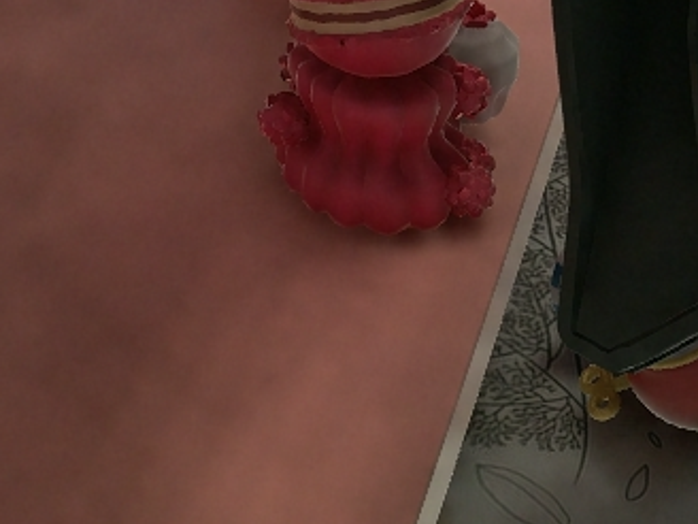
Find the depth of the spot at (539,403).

about 305 millimetres

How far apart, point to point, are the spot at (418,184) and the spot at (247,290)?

about 35 millimetres

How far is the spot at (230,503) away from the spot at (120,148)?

about 94 millimetres

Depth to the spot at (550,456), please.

about 295 millimetres

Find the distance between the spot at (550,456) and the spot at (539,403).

about 13 millimetres

